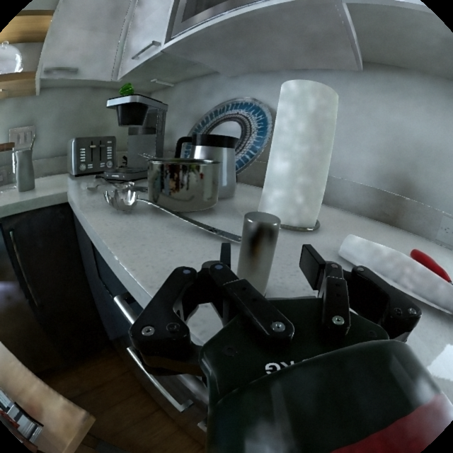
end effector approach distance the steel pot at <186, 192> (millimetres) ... 228
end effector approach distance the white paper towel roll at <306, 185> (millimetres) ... 200
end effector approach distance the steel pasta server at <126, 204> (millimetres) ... 254
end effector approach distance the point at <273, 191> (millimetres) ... 227
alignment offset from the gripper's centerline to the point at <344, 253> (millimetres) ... 148 to the right and 54 down
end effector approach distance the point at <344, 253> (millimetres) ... 101
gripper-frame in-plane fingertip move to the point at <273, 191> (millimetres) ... 54 to the right and 17 up
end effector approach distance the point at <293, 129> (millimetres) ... 211
